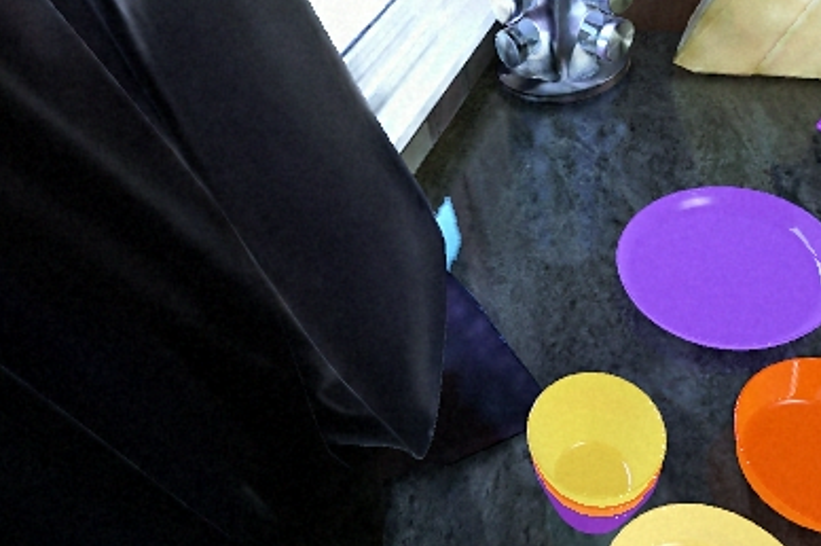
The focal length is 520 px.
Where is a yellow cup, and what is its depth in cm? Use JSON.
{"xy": [608, 445], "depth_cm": 36.9}
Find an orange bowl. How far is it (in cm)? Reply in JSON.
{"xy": [803, 441], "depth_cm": 37.9}
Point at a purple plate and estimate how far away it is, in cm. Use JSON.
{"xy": [714, 240], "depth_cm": 49.9}
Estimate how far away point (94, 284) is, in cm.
25.4
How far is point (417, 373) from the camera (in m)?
0.394
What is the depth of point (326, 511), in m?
0.405
